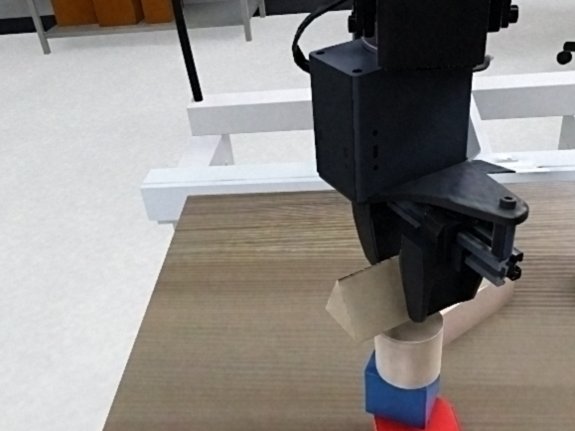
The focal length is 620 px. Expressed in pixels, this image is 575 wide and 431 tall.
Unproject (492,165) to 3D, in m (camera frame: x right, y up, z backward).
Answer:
(0.192, 0.047, -0.591)

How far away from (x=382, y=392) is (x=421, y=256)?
103 mm

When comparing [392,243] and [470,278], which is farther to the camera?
[392,243]

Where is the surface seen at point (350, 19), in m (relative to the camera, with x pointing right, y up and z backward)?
(0.018, 0.055, -0.178)

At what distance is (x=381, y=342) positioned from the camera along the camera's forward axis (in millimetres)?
272

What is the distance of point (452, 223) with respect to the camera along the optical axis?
214 mm

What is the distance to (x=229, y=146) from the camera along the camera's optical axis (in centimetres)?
85.6

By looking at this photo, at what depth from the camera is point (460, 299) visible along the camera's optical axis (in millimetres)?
253

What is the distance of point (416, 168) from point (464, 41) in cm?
5.1

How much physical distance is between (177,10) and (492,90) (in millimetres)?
386

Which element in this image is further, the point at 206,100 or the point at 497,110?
the point at 206,100

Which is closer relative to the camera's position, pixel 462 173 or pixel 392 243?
pixel 462 173

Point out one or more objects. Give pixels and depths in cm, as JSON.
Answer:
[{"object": "wooden triangular wedge", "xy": [379, 298], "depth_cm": 24.7}]

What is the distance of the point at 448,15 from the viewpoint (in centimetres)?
17.0

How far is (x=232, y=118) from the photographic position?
800mm

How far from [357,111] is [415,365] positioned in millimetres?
130

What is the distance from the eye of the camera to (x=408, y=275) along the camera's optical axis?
9.09 inches

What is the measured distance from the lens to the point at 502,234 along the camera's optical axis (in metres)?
0.198
